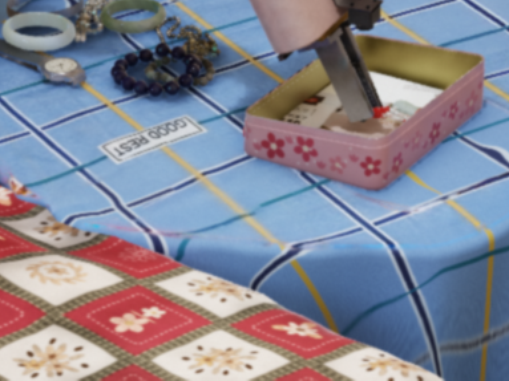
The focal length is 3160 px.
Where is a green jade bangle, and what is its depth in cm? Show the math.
Position in the image: (130, 4)
Opposite edges: (100, 15), (166, 15)
Span in the image = 166 − 100 = 66 px
Physical span ≈ 6.6 cm
Distance = focal length × physical span ÷ span in the image = 3160 × 6.6 ÷ 66 = 316.0 cm
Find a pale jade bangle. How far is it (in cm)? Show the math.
Position in the image: (67, 35)
Opposite edges: (2, 31), (75, 31)
Span in the image = 75 − 2 = 73 px
Physical span ≈ 7.2 cm
Distance = focal length × physical span ÷ span in the image = 3160 × 7.2 ÷ 73 = 311.7 cm
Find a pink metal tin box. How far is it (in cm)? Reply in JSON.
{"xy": [366, 173], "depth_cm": 285.4}
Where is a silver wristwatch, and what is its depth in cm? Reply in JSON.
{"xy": [47, 68], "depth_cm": 305.6}
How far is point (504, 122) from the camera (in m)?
2.980
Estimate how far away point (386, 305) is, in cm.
280.6
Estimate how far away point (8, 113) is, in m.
3.001
